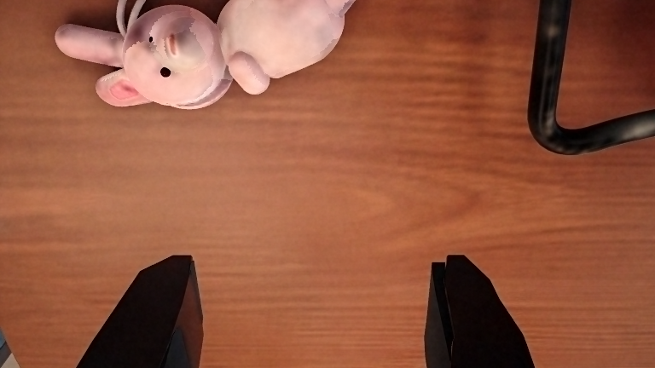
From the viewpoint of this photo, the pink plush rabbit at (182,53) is 17.2 cm away.
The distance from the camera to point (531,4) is 19.9 cm.
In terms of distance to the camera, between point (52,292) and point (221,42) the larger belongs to point (52,292).
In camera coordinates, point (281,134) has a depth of 22.8 cm.
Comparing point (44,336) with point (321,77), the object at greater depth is point (44,336).
